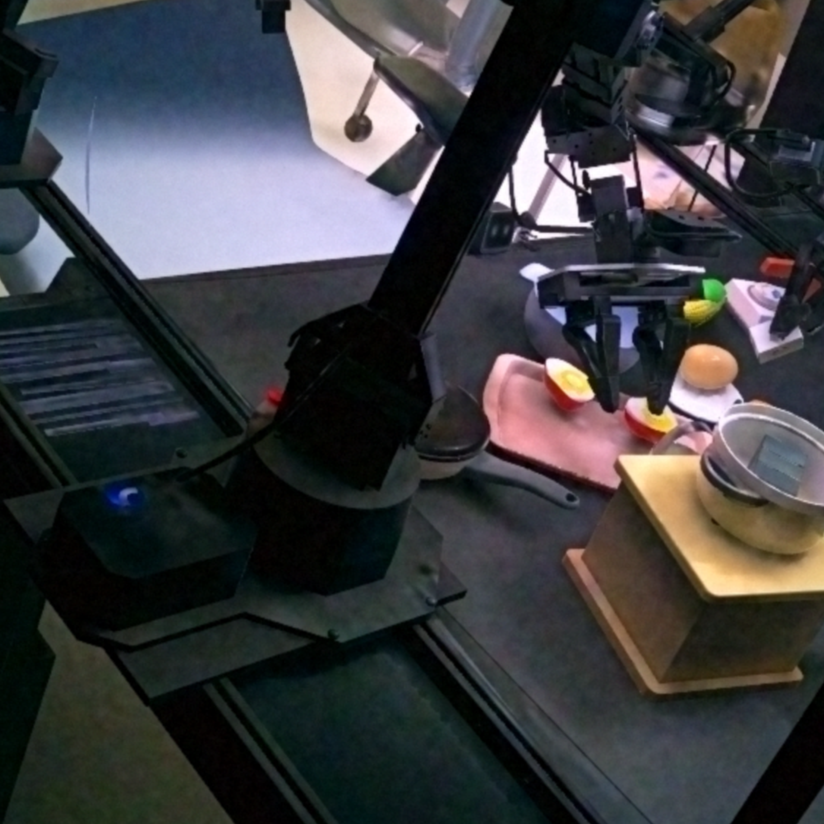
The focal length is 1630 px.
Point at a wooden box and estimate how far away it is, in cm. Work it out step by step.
Pixel: (736, 638)
Edges: (595, 528), (800, 658)
Size in the image = √((800 - 595)² + (658 - 528)²) = 243 px
Physical size ≈ 18.6 cm
Depth = focal length · physical size / size in the image = 1630 · 18.6 / 243 = 124.8 cm
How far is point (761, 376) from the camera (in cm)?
166.1
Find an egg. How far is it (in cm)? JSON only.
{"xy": [712, 360], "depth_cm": 155.9}
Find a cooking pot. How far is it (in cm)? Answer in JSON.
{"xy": [774, 512], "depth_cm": 117.1}
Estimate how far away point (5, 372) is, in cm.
120.9
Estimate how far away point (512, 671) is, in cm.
115.8
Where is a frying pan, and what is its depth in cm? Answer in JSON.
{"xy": [491, 467], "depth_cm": 129.4}
